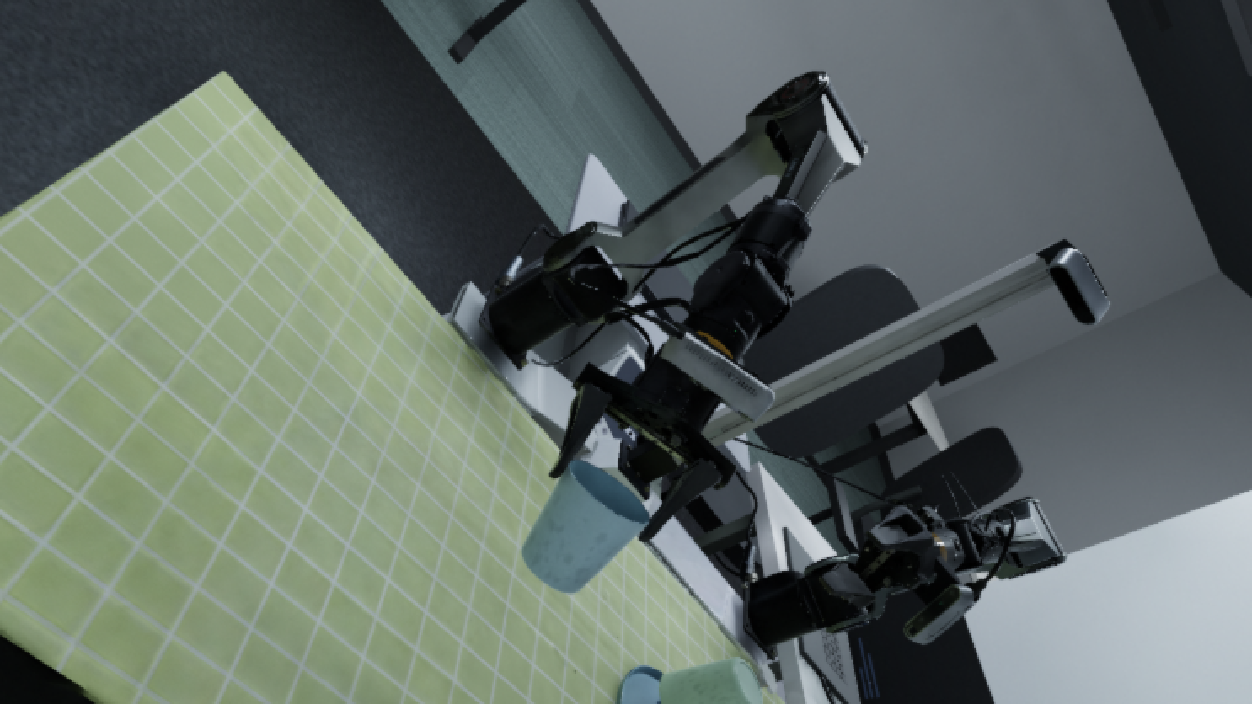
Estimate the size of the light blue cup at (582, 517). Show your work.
Physical size ≈ 10.3 cm
Edge pixels: (530, 570), (619, 481)
Apparent size = √((619 − 530)² + (570 − 481)²) = 126 px
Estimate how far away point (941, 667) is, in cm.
154.9
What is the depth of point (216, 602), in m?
0.58
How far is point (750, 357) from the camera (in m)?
2.48
